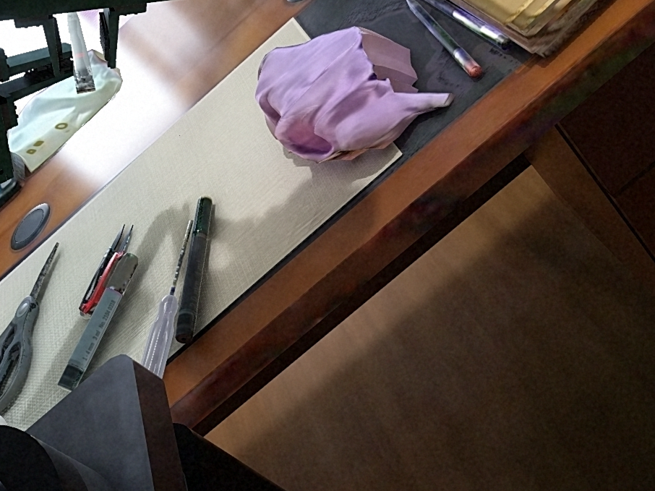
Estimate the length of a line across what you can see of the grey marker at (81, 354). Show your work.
Real span ≈ 9.2 cm
Edges: (64, 389), (114, 290)
Span in pixels = √((114 − 64)² + (389 − 290)²) = 111 px
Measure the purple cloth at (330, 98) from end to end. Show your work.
Real span ≈ 12.9 cm
Edges: (265, 117), (416, 74)
Span in pixels = √((416 − 265)² + (117 − 74)²) = 157 px
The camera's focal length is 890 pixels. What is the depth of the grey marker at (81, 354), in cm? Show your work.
Depth = focal length × real span ÷ span in pixels = 890 × 9.2 ÷ 111 = 73.8 cm
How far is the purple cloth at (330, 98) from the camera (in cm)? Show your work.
Depth = focal length × real span ÷ span in pixels = 890 × 12.9 ÷ 157 = 73.1 cm
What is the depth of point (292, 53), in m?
0.769
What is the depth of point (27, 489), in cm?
21.9
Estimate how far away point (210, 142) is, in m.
0.870
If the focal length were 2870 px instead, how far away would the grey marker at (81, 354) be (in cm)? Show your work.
Depth = focal length × real span ÷ span in pixels = 2870 × 9.2 ÷ 111 = 237.9 cm
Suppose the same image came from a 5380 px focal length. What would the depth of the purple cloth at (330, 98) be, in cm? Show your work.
Depth = focal length × real span ÷ span in pixels = 5380 × 12.9 ÷ 157 = 442.1 cm
